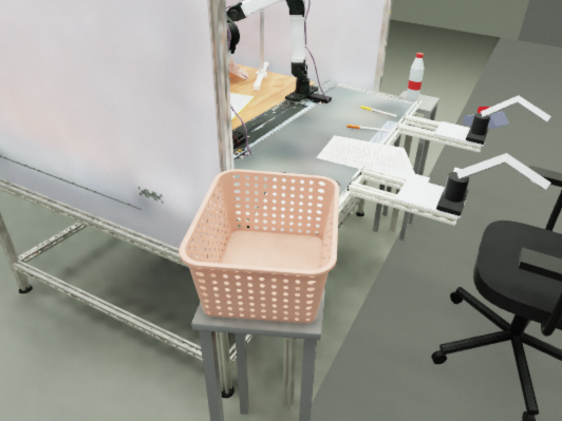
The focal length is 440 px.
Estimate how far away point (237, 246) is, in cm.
106.0
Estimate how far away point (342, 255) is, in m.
2.24
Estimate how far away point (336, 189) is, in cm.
100.3
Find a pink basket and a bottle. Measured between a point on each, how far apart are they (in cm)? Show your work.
Pink basket: pixel (256, 272), depth ≈ 78.3 cm
Bottle: pixel (415, 84), depth ≈ 200.5 cm
Offset in the image plane ≈ 81.5 cm
Depth offset = 200.5 - 78.3 = 122.2 cm
Distance = √(offset in the image plane² + depth offset²) = √(81.5² + 122.2²) = 146.9 cm
